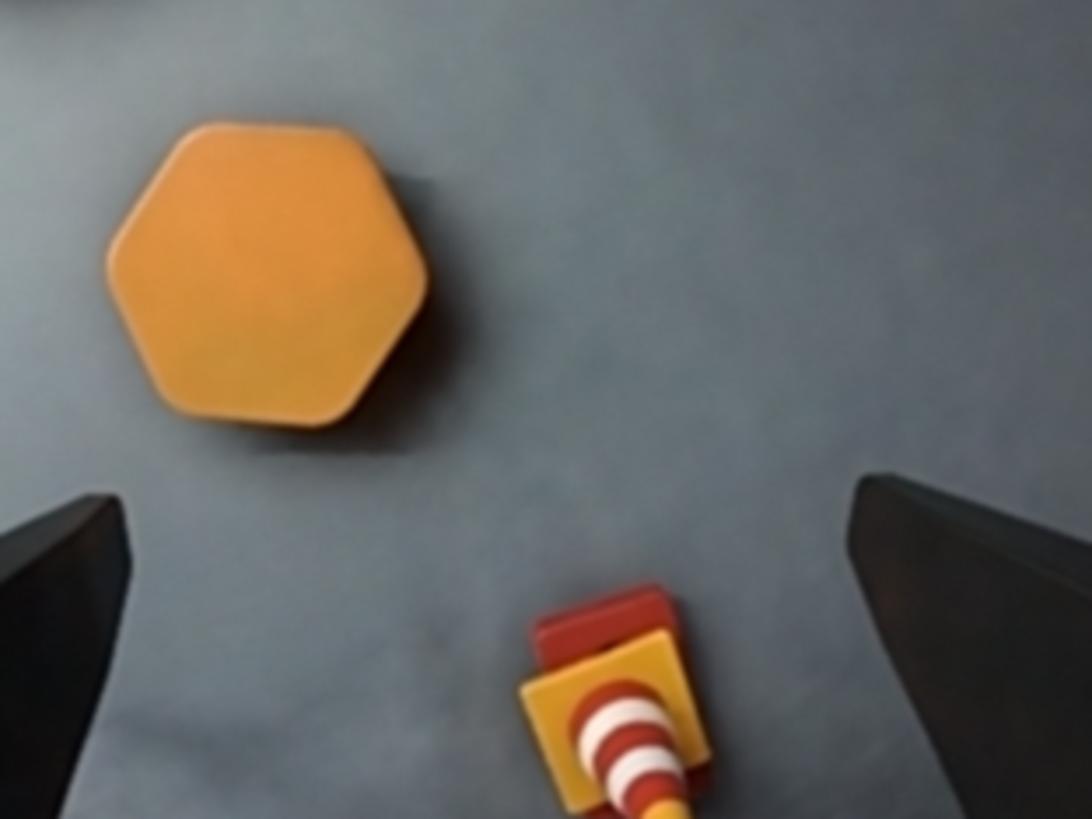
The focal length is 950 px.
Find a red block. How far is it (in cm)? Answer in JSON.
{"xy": [617, 614], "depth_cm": 16.0}
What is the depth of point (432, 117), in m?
0.159
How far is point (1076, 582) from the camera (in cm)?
6.6
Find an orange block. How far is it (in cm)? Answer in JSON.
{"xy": [222, 320], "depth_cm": 14.6}
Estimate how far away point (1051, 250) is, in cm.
16.1
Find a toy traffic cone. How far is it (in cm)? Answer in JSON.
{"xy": [600, 701], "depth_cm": 15.4}
